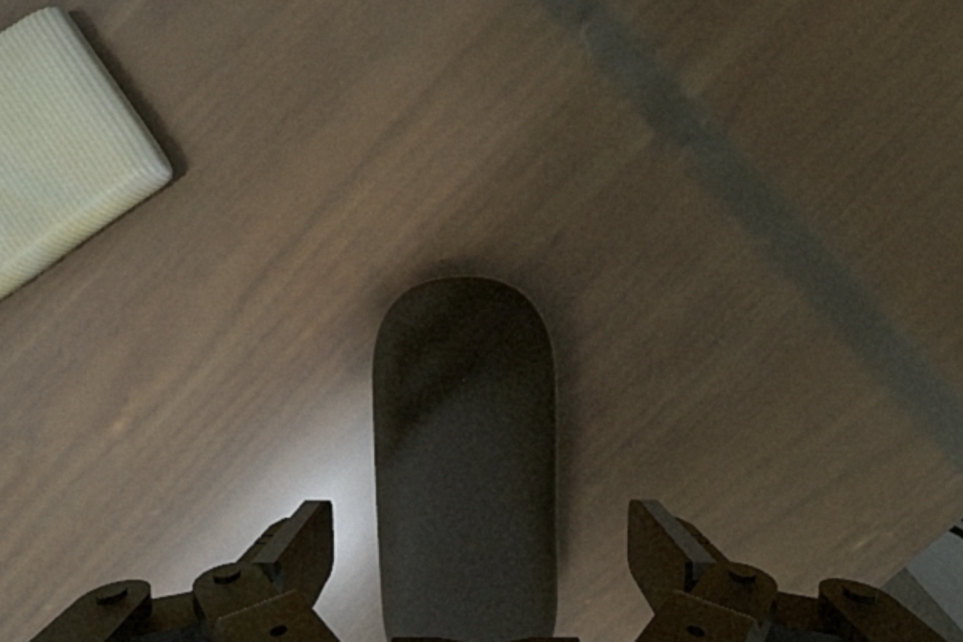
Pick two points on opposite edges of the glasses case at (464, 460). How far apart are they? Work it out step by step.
Physical span ≈ 6.6 cm
Endpoints: (374, 463), (557, 457)
Span in the image = √((557 − 374)² + (463 − 457)²) = 183 px
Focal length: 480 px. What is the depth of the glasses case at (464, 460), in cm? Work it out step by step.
Depth = focal length × physical span ÷ span in the image = 480 × 6.6 ÷ 183 = 17.3 cm
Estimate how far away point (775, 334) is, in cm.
20.3
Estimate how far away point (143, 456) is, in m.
0.207
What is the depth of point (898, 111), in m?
0.194
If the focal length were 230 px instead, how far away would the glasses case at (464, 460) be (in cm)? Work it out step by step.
Depth = focal length × physical span ÷ span in the image = 230 × 6.6 ÷ 183 = 8.3 cm
